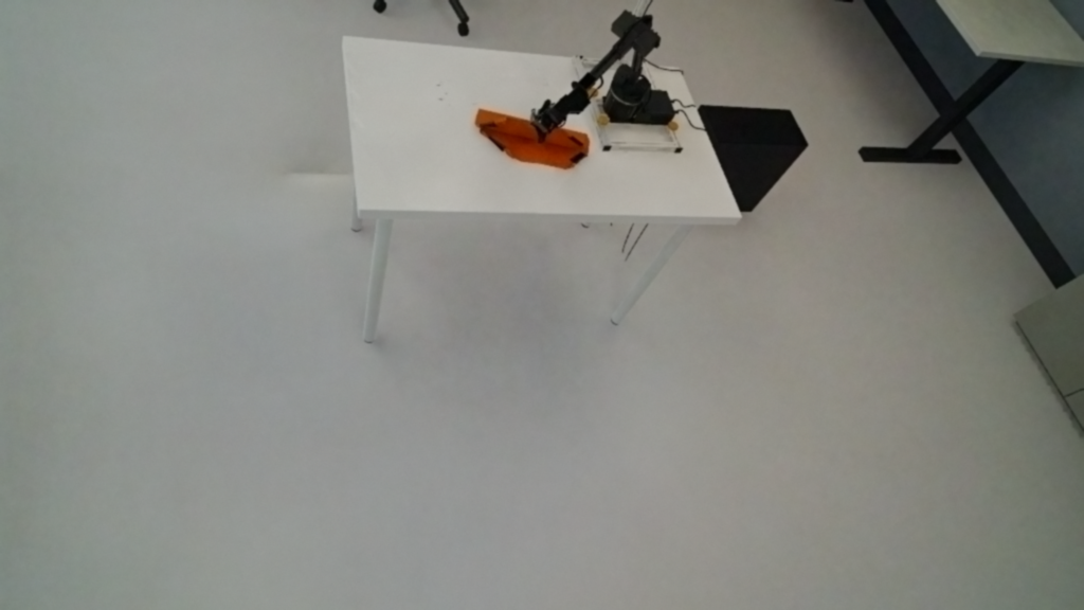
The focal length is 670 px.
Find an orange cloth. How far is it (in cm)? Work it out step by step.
Position in the image: (524, 139)
Edge pixels: (479, 130), (587, 155)
Apparent size = sqrt((587 - 479)^2 + (155 - 130)^2) = 111 px
Physical size ≈ 28.5 cm
Depth = focal length * physical size / apparent size = 670 * 28.5 / 111 = 172.0 cm
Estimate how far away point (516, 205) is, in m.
1.601
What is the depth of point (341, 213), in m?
2.328
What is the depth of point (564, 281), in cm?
244.8
